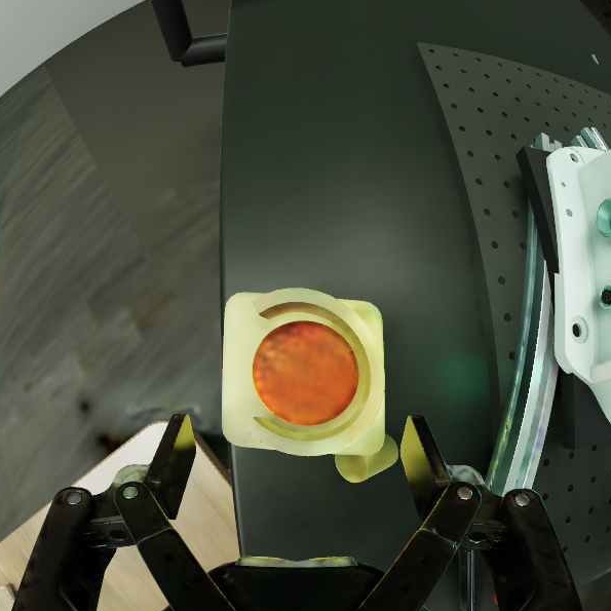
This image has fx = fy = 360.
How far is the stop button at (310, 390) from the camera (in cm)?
14.5
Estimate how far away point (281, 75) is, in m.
0.263
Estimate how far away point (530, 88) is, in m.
0.253
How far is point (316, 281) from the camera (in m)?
0.231
